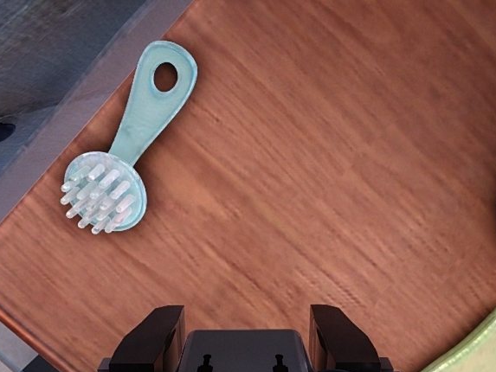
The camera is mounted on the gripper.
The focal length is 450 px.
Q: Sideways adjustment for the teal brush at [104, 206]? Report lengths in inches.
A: Left 2.5 in
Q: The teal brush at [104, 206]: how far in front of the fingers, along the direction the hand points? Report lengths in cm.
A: 3.0 cm
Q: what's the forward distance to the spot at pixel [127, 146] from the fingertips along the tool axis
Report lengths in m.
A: 0.050 m
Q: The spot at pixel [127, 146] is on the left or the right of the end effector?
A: Left
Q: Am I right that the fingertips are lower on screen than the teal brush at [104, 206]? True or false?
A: True
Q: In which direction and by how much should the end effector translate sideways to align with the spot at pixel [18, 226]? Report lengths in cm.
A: Left 11.9 cm
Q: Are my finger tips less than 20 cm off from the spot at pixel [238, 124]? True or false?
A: True
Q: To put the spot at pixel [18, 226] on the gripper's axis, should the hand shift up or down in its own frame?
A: Up
